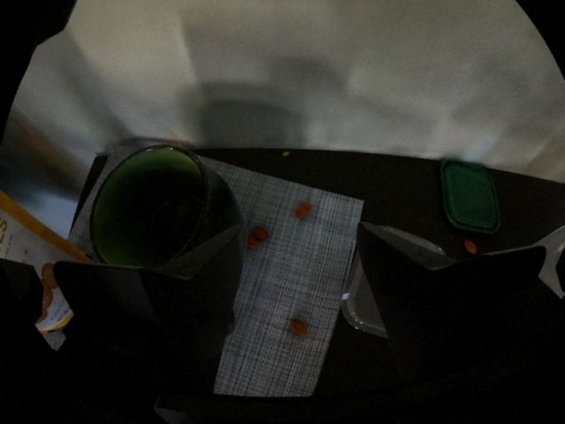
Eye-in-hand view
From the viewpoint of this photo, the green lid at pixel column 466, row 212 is 23 centimetres away.
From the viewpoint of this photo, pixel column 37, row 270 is 15 centimetres away.
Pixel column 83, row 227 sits 24 centimetres from the camera.
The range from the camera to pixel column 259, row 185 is 25 centimetres.
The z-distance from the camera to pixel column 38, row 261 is 15 centimetres.
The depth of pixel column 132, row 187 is 17 centimetres.
